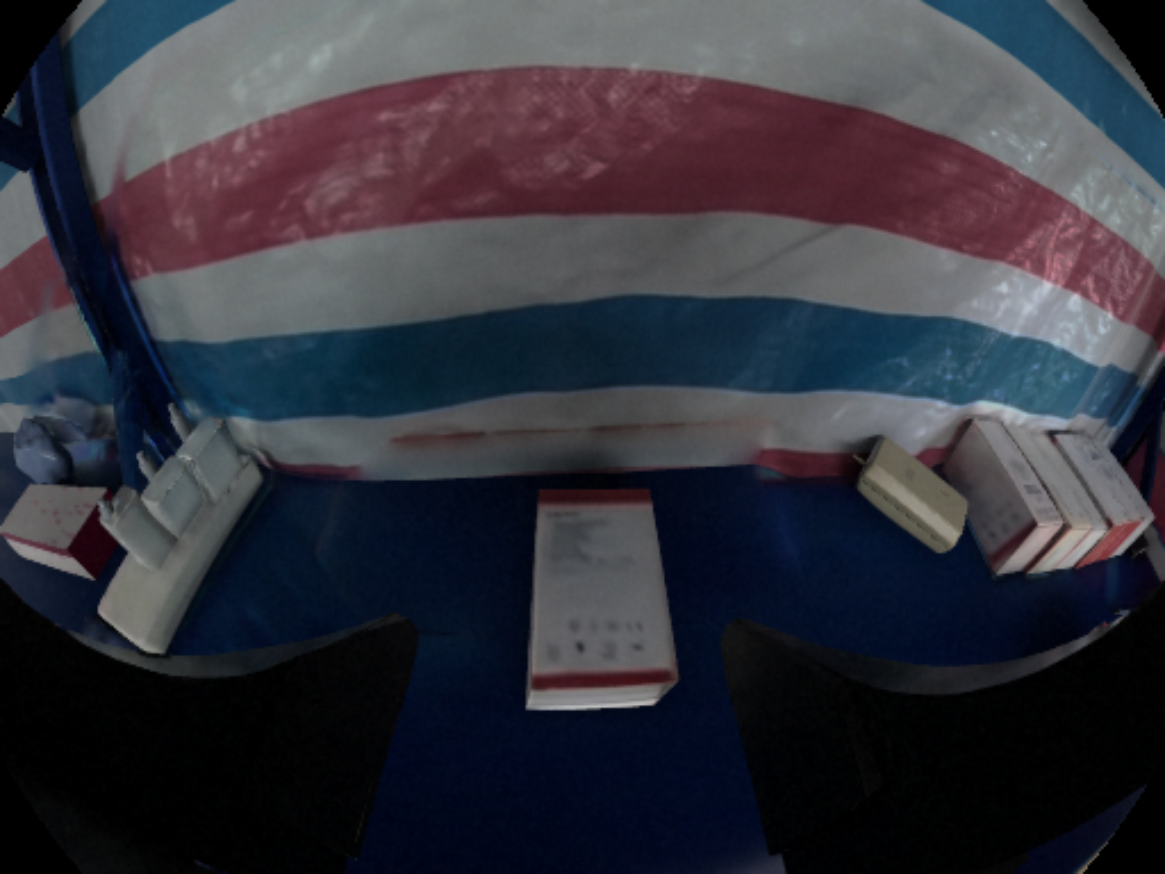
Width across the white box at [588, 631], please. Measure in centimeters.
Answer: Best guess: 7.0cm.
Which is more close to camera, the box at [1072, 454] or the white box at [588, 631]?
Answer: The white box, by the look of it.
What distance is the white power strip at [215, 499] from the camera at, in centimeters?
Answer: Roughly 27.6cm from the viewpoint.
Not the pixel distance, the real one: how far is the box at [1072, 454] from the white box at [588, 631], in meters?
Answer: Straight line: 0.513m.
